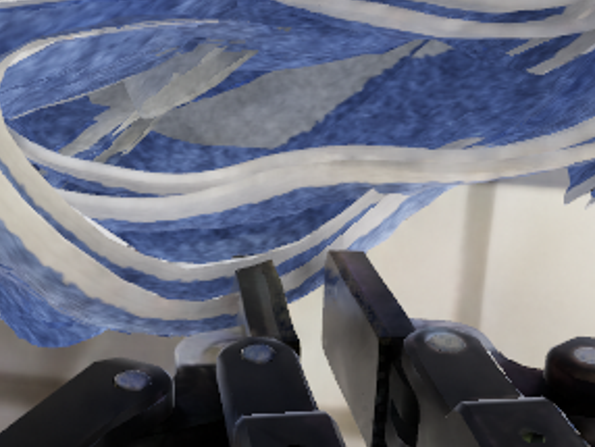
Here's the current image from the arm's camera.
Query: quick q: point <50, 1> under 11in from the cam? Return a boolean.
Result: true
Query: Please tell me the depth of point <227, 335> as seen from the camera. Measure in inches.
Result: Roughly 5.7in from the viewpoint.
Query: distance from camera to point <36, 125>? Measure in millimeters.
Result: Somewhere near 190mm.
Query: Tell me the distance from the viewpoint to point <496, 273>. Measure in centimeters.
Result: Somewhere near 29.2cm.
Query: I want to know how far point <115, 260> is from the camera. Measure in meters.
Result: That's 0.145m.
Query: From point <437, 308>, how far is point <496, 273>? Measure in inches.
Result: The distance is about 0.8in.
